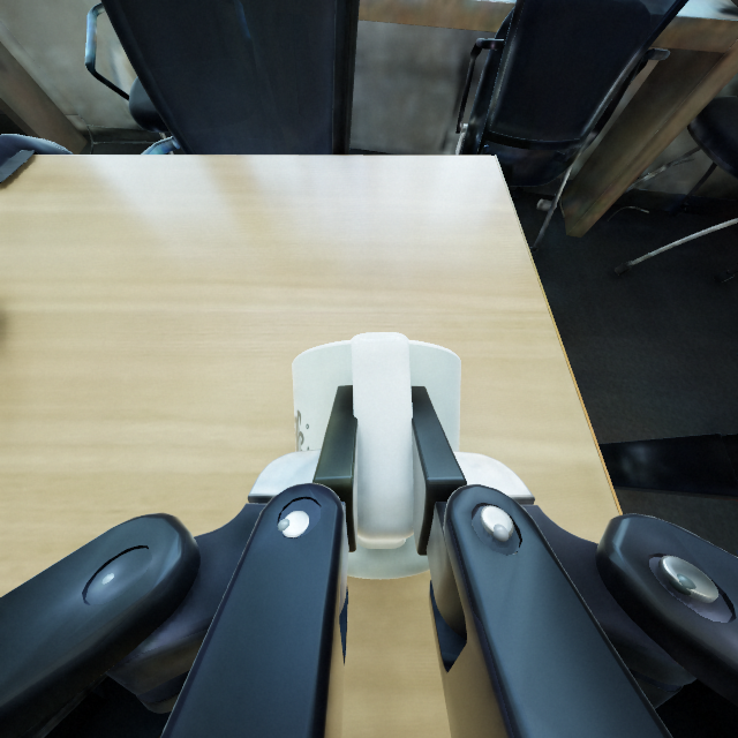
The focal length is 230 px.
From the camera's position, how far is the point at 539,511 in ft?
0.13

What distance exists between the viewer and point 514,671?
0.02 meters

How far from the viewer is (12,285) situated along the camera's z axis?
228 millimetres

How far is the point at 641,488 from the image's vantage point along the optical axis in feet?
1.31

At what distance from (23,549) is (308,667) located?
267 millimetres

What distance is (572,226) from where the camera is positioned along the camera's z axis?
125.2cm

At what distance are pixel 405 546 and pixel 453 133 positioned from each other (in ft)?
6.03

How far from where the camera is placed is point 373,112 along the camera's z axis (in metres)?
1.25

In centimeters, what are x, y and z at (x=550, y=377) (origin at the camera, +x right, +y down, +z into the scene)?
(15.1, 0.7, 19.4)

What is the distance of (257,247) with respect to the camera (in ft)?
0.81

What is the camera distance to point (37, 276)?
0.23 metres

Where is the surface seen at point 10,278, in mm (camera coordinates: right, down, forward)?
(-355, -90, 231)

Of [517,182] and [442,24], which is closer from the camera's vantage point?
[442,24]

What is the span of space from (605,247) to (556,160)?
65.4cm

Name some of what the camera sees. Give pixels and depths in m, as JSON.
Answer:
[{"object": "chair", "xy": [541, 117], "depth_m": 0.785}]

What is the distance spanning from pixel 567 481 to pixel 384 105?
70.85 inches

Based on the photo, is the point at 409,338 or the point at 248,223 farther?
the point at 248,223

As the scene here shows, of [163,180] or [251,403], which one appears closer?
[251,403]
